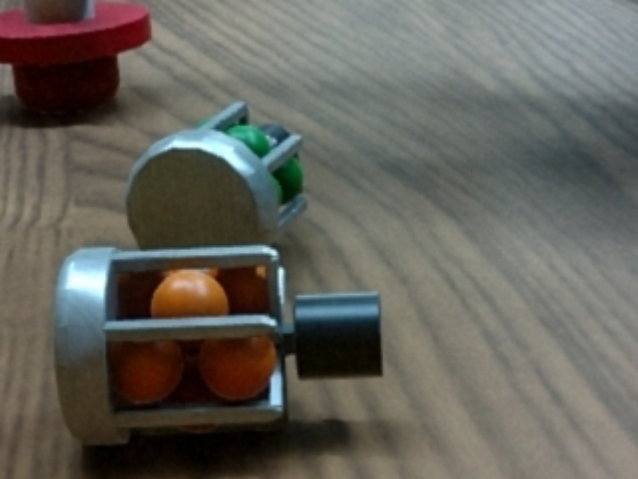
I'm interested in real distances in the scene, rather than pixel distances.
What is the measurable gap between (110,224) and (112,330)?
0.429ft

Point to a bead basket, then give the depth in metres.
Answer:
(172,330), 0.236 metres

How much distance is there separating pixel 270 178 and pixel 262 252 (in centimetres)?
7.1

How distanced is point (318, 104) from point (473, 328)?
0.591 feet

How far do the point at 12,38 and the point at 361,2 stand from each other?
19.0 centimetres

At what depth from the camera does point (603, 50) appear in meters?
0.502

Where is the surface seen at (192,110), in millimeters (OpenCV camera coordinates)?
(-36, -37, 464)

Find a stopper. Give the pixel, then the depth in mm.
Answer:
(70, 36), 452 mm

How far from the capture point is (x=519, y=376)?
0.269 metres

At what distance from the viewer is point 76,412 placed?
239mm

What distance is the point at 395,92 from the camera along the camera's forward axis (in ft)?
1.535

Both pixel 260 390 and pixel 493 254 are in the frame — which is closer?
pixel 260 390

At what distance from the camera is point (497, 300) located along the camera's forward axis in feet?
0.995

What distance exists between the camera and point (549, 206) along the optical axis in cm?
35.6

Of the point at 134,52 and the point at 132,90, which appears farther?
the point at 134,52

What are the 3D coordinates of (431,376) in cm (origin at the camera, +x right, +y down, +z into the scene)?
(1.9, 2.3, 27.1)

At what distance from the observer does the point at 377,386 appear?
269 millimetres

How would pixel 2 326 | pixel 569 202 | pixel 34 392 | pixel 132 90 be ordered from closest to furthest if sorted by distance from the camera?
pixel 34 392 → pixel 2 326 → pixel 569 202 → pixel 132 90

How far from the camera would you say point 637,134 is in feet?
1.336
